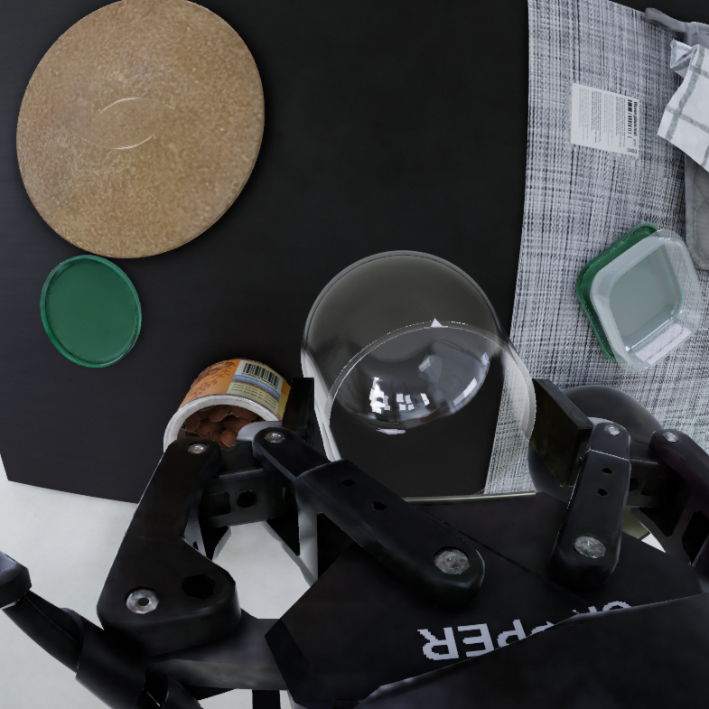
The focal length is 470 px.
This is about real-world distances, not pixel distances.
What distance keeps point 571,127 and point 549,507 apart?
0.289 metres

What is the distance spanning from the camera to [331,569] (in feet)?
0.255

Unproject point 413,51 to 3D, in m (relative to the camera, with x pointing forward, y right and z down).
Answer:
(0.261, 0.040, -0.196)

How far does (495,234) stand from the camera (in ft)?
1.011

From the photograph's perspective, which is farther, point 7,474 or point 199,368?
point 7,474

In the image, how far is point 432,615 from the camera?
0.217 feet

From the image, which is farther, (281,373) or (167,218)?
(281,373)

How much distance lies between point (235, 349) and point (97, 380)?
0.117m

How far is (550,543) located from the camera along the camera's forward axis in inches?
3.20

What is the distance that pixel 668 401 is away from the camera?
1.199 ft

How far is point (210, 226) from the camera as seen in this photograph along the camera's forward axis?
0.293 m

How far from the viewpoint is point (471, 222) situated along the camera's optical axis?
30.4 centimetres

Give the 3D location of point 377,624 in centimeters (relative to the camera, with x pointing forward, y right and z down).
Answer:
(6.5, 0.4, 4.2)

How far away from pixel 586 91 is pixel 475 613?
1.109 ft

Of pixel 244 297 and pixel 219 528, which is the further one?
pixel 244 297

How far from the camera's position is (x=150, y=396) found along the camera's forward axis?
33.7 centimetres
